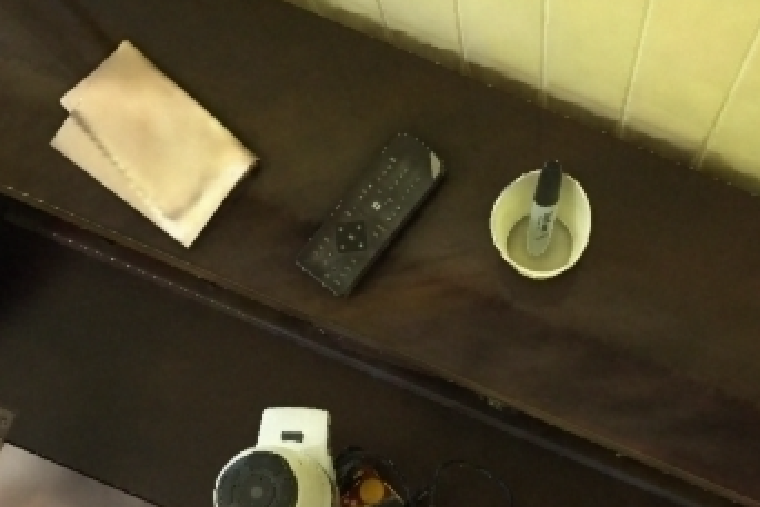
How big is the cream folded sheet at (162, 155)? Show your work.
Physical span ≈ 17.7 cm
Edge pixels: (79, 84), (219, 204)
Span in pixels = √((219 − 79)² + (204 − 84)²) = 184 px
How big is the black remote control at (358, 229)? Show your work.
Physical span ≈ 15.9 cm
Edge pixels: (317, 281), (426, 146)
Span in pixels = √((426 − 317)² + (281 − 146)²) = 174 px
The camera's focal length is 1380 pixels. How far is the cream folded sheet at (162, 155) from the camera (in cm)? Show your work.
Distance from the camera = focal length × physical span ÷ span in pixels = 1380 × 17.7 ÷ 184 = 132.8 cm
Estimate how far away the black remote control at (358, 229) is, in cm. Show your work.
Distance from the camera = focal length × physical span ÷ span in pixels = 1380 × 15.9 ÷ 174 = 126.1 cm
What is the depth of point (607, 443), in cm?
127.5
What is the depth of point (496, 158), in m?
1.300
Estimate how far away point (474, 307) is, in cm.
128.3
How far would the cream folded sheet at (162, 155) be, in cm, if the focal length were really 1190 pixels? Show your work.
Distance from the camera = focal length × physical span ÷ span in pixels = 1190 × 17.7 ÷ 184 = 114.5 cm
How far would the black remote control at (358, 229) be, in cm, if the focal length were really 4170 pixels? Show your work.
Distance from the camera = focal length × physical span ÷ span in pixels = 4170 × 15.9 ÷ 174 = 381.1 cm
